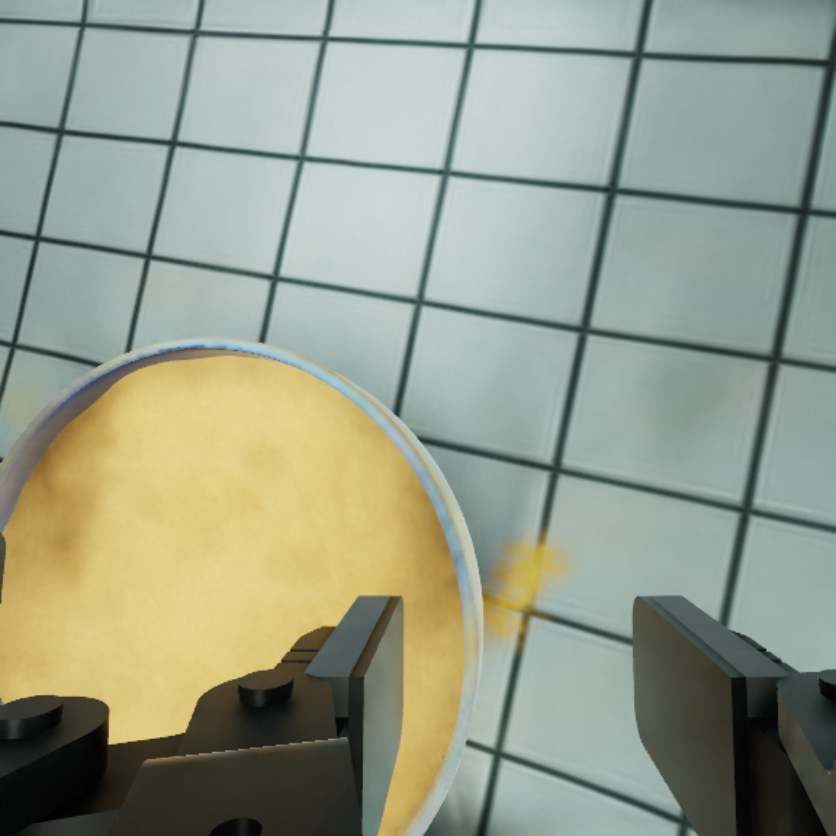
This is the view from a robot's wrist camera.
Compared with the fingertips, the spot at pixel column 549, row 55 sits off to the side by 1.5 centimetres right.
Moving straight along its axis, the tool tip reaches the level of the spot at pixel column 549, row 55 after 7.2 centimetres.
Getting the fingertips onto the spot at pixel column 624, row 169 requires moving 3.4 centimetres right, 10.6 centimetres up and 6.7 centimetres forward.
The distance from the fingertips to the spot at pixel column 116, row 19 is 24.4 centimetres.
Relative to where the jaws point in the wrist view, the spot at pixel column 549, row 55 is 14.0 centimetres up.
